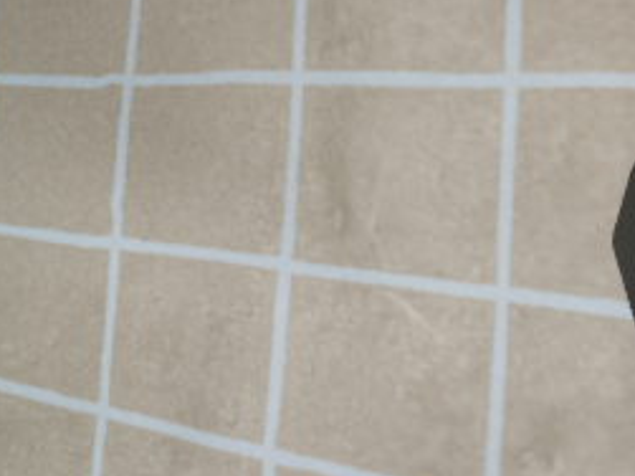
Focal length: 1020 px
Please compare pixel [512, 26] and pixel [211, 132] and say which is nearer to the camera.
Pixel [512, 26]

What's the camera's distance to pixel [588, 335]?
18.2cm

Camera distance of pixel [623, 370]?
17.9cm

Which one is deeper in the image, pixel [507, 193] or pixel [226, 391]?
Pixel [226, 391]

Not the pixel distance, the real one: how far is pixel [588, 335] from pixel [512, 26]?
5.7cm

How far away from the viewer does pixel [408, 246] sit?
19.9cm

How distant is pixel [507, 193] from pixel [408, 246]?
2.3cm

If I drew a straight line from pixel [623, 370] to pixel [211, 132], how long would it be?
9.9cm

